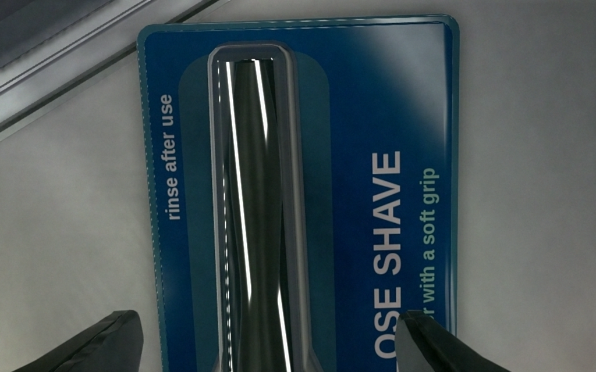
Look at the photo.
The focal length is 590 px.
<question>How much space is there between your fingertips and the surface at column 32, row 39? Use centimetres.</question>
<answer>The surface at column 32, row 39 is 16.6 cm away.</answer>
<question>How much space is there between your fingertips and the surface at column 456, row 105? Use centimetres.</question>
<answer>The surface at column 456, row 105 is 9.6 cm away.</answer>
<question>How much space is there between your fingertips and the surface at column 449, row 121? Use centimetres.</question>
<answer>The surface at column 449, row 121 is 9.1 cm away.</answer>
